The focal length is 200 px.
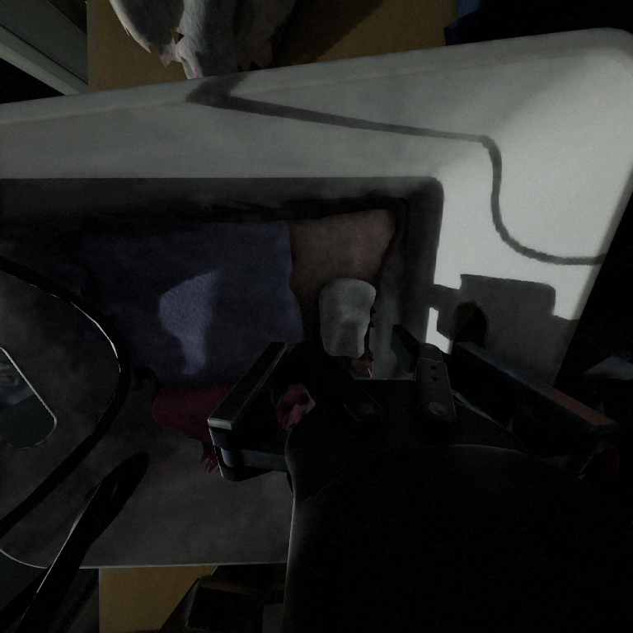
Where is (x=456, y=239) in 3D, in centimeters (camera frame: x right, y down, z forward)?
(10.1, -5.6, 14.2)

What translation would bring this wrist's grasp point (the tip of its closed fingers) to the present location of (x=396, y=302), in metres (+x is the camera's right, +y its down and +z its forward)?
(0.065, -0.031, 0.071)

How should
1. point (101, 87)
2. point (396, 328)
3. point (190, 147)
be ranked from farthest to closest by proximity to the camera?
point (101, 87)
point (396, 328)
point (190, 147)

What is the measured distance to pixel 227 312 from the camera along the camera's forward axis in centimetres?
18.4

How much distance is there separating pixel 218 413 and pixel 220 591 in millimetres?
849

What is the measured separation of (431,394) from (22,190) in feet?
0.747

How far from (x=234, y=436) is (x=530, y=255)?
0.152 m

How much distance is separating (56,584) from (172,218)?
202 millimetres

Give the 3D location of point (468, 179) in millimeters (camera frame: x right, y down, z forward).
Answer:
(96, -87, 124)

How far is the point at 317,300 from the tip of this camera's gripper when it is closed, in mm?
60

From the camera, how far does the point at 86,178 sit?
0.327 ft

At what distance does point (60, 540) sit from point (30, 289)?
0.761 feet

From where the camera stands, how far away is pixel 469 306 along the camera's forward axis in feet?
0.813

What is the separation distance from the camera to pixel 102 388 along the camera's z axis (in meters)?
0.230

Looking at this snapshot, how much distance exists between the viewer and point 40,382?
0.183 m

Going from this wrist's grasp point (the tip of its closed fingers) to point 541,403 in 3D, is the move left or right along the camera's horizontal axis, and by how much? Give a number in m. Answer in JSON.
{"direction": "right", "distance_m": 0.056}

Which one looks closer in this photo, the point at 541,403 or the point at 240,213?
the point at 541,403

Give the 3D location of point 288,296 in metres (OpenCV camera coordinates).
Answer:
(-0.025, -0.018, 0.178)

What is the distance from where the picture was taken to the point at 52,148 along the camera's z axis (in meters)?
0.075

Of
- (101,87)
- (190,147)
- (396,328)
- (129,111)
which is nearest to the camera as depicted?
(129,111)

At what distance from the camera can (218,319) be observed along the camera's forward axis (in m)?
0.186

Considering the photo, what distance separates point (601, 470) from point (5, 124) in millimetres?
631

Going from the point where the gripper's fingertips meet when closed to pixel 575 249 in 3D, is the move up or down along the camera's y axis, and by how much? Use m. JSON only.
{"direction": "up", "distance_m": 0.041}

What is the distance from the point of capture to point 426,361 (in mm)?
99

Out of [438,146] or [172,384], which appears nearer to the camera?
[438,146]

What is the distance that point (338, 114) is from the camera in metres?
0.070

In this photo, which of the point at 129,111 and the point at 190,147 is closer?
the point at 129,111
